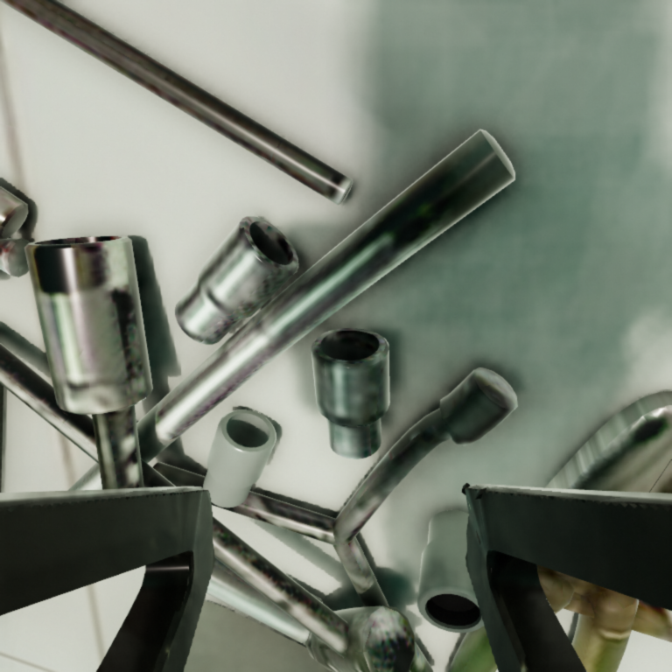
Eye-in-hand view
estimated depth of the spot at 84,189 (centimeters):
17
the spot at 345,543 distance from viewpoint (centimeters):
20
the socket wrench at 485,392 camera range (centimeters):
15
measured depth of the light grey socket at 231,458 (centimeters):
18
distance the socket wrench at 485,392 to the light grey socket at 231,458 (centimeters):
9
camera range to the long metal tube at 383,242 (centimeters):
13
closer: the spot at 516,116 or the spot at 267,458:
spot at 516,116
